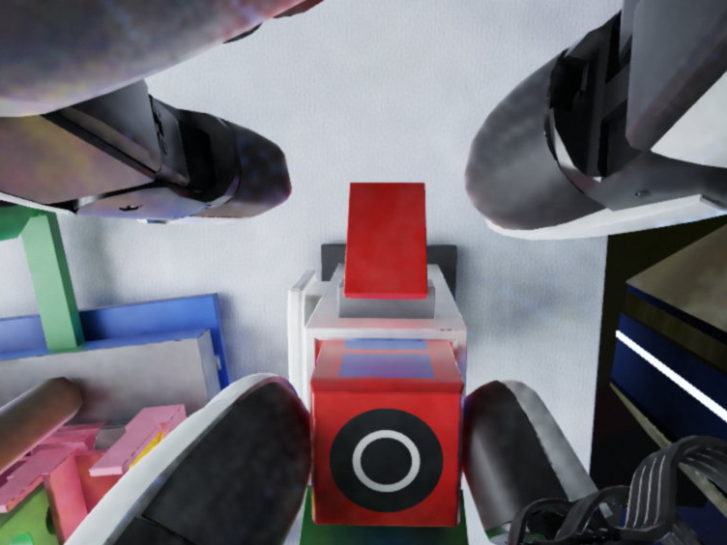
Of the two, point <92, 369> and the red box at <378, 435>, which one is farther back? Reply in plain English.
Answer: Point <92, 369> is the farther one.
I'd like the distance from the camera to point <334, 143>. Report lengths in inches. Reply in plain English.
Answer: 8.6 inches.
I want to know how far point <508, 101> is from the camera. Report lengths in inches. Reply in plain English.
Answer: It's 4.0 inches away.
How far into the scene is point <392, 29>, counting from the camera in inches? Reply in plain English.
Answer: Roughly 8.2 inches from the viewpoint.
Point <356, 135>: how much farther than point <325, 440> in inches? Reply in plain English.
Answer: Roughly 4.2 inches farther from the camera.
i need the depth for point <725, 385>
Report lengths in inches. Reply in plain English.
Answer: About 19.9 inches from the camera.
